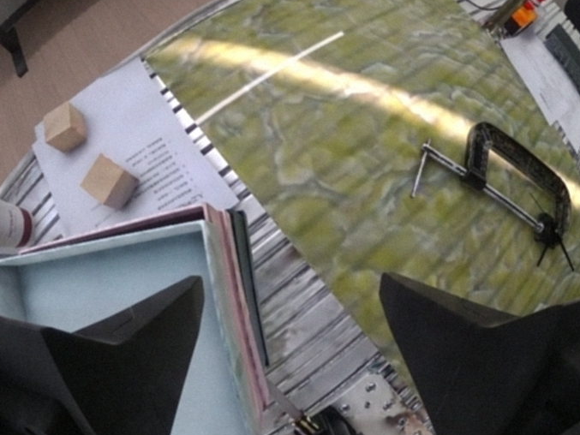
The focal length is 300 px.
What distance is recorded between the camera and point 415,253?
38.8 centimetres

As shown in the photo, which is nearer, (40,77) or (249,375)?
(249,375)

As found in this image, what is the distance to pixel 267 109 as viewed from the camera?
0.40 metres

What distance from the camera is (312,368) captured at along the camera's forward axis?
358 millimetres

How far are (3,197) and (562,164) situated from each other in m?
1.08

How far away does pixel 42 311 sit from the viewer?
0.14 m

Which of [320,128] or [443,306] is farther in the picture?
[320,128]

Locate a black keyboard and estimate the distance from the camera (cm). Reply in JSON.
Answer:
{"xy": [576, 80], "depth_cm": 47.3}

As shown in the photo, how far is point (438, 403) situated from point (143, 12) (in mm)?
1823

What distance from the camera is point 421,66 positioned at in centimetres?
42.9

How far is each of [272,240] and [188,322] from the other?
0.956ft

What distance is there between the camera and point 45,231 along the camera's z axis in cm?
35.7

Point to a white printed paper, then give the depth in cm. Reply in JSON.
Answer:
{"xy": [573, 116], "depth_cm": 46.5}

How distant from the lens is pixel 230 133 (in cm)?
38.6

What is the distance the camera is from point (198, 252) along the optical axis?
152 mm

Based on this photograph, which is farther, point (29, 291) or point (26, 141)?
point (26, 141)

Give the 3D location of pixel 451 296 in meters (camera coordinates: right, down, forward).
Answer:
(0.047, 0.023, 0.076)

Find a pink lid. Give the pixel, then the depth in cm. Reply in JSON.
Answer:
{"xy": [240, 295], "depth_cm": 20.1}

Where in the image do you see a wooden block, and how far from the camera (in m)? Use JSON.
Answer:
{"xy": [62, 131], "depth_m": 0.316}

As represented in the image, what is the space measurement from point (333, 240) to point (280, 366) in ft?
0.60

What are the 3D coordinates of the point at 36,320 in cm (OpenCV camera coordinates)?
(-16.9, 6.7, 14.0)
